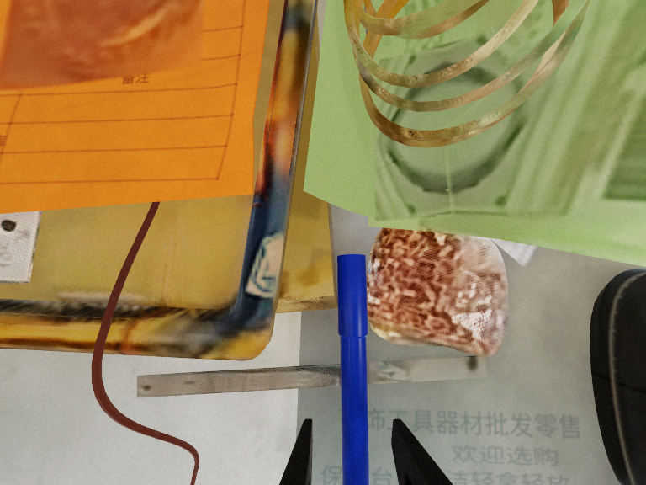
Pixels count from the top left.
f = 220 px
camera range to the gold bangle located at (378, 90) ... 8.2cm
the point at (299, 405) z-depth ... 10.8cm
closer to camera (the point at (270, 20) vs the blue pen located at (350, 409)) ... the point at (270, 20)
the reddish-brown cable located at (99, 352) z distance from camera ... 4.6cm
